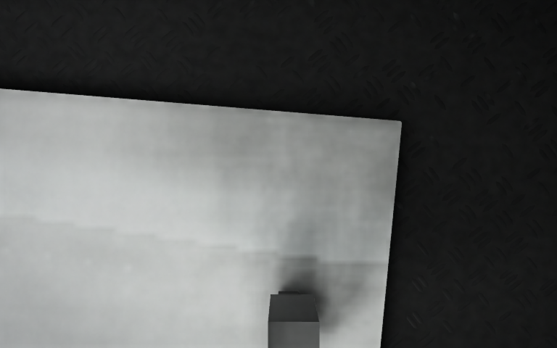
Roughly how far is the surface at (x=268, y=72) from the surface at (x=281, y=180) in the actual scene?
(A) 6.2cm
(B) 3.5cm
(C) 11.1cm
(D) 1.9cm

B

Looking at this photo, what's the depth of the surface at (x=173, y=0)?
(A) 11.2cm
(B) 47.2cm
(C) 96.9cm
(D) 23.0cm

A

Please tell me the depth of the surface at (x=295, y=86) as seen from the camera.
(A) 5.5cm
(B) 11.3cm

B

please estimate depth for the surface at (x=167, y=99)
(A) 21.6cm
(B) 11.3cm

B

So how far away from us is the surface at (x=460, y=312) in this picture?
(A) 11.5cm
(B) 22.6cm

A

